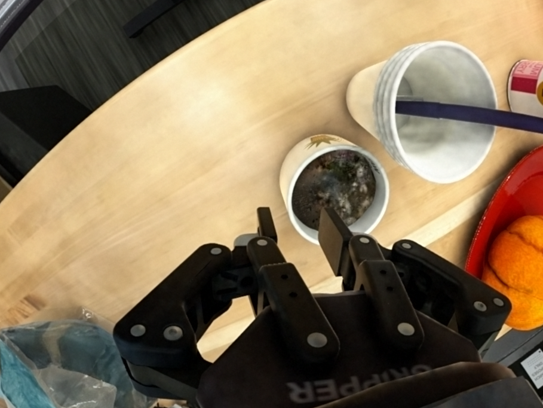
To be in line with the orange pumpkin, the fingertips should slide 278 mm right.
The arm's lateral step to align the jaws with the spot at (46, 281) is 263 mm left.
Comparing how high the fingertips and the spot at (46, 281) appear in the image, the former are higher.
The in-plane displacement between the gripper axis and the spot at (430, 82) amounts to 110 mm right and 86 mm up.
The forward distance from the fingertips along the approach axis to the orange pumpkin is 12 mm.
